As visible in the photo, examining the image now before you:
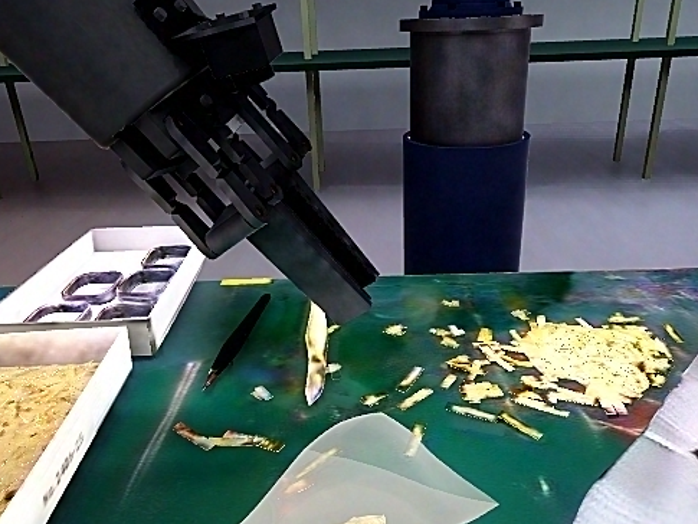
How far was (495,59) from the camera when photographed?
0.702 meters

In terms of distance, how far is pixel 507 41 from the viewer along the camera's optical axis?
69.8 cm

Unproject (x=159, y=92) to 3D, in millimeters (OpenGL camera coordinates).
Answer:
(-67, 60, -203)

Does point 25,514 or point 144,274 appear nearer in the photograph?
point 25,514

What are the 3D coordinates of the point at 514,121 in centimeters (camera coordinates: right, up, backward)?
(21.8, 18.5, -74.9)

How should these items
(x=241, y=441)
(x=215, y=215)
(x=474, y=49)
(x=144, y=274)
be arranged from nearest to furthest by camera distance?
(x=215, y=215) → (x=241, y=441) → (x=144, y=274) → (x=474, y=49)

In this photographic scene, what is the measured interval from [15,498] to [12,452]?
0.061 m

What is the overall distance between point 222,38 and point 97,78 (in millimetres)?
47

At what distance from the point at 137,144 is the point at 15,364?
0.786 feet

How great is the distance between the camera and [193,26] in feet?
0.756

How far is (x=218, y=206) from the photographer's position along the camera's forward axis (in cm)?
24.9

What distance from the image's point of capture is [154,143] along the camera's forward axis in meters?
0.209

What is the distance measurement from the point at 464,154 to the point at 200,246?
56.4 centimetres

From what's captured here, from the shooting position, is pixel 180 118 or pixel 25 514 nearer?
pixel 180 118

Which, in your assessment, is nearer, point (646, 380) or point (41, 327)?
point (646, 380)

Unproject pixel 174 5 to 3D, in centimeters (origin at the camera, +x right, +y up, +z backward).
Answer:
(-6.9, 10.2, -22.7)

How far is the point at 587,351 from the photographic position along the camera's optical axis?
36.9cm

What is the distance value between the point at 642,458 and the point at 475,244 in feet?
1.751

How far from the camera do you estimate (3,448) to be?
294 mm

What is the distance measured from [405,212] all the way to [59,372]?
0.570 m

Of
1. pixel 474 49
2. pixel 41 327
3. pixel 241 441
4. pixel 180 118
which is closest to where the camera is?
pixel 180 118

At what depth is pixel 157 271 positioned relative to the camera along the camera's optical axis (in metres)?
0.501

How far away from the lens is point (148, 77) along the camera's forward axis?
20.2 cm
